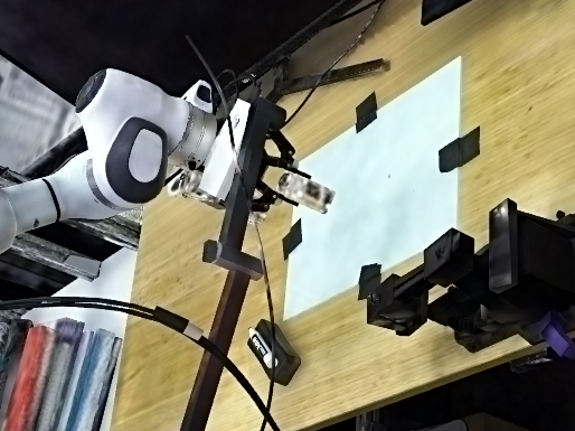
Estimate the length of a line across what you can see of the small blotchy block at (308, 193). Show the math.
Actual size ≈ 8.6 cm
Edge pixels: (279, 180), (330, 203)
Apparent size = √((330 − 279)² + (203 − 180)²) = 56 px
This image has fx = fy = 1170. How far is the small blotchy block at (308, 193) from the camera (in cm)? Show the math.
Depth = focal length × actual size ÷ apparent size = 1170 × 8.6 ÷ 56 = 179.7 cm
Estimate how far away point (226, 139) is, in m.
1.573
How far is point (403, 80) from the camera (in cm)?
181.6
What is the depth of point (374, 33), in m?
1.930
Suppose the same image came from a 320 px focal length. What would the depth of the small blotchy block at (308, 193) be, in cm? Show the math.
Depth = focal length × actual size ÷ apparent size = 320 × 8.6 ÷ 56 = 49.1 cm
